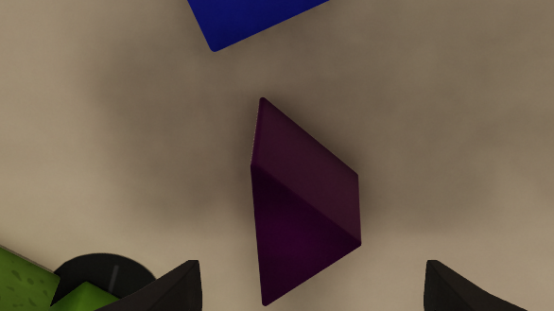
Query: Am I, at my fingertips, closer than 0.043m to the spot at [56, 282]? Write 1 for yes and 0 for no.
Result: 0
